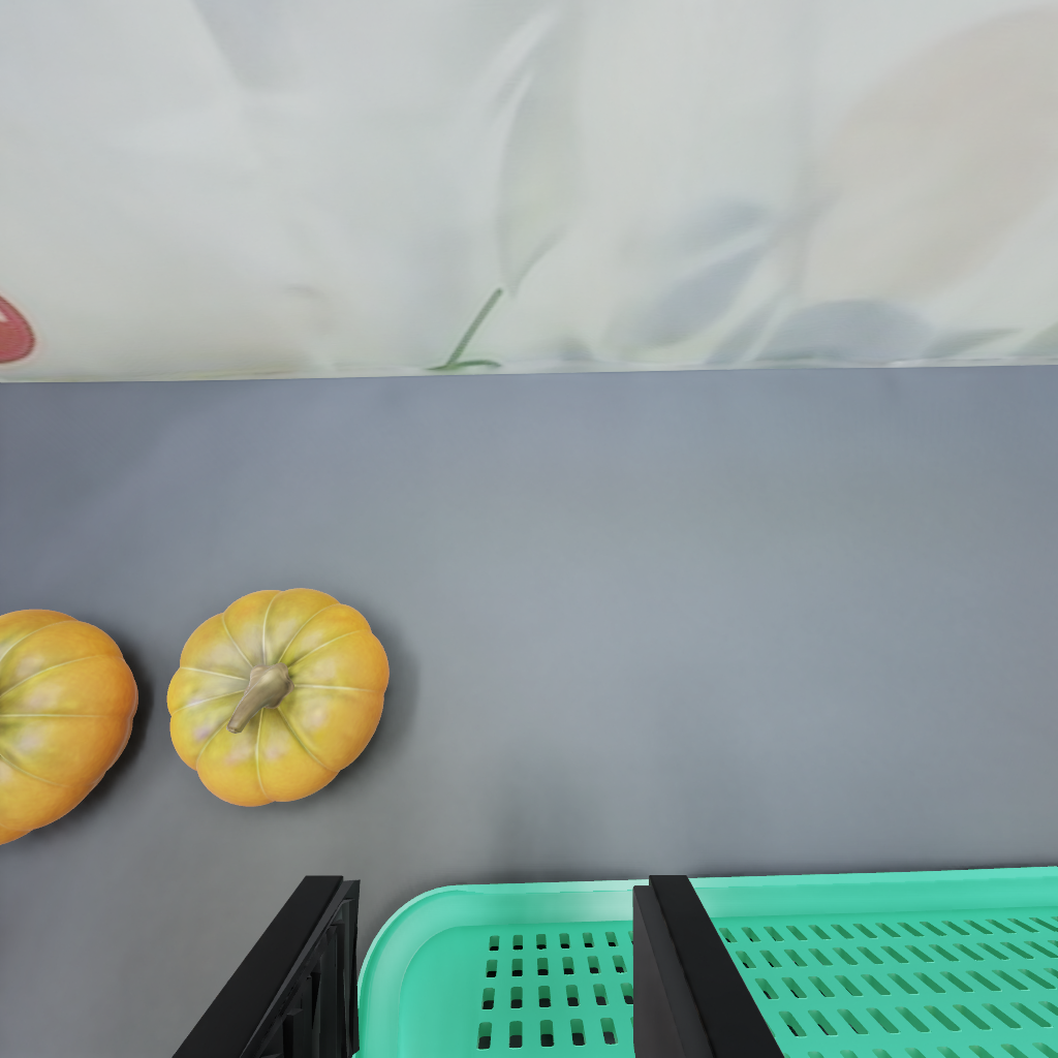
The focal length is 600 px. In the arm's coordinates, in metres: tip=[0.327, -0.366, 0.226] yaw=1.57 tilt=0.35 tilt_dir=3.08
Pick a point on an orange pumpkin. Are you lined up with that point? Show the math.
Orange pumpkin: at (255, 726)
Going straight down, the gripper lands at: (506, 852)
Offset right in the picture ≈ -0.085 m
Offset up in the picture ≈ 0.043 m
Picture right, in the arm's axes = (cos(yaw), sin(yaw)) = (cos(1.57), sin(1.57)) = (0.001, 1.000)
Picture up, in the arm's axes = (-sin(yaw), cos(yaw)) = (-1.000, 0.001)
Move = offset right × picture right + offset up × picture up = -0.085 × (0.001, 1.000) + 0.043 × (-1.000, 0.001) = (-0.043, -0.085) m
Target = tip + move = (0.327, -0.366) + (-0.043, -0.085) = (0.284, -0.451) m
Length of the move = √((-0.043)² + (-0.085)²) = 0.095 m
Lined up (within 0.02 m)? 0.095 ≥ 0.02, so no
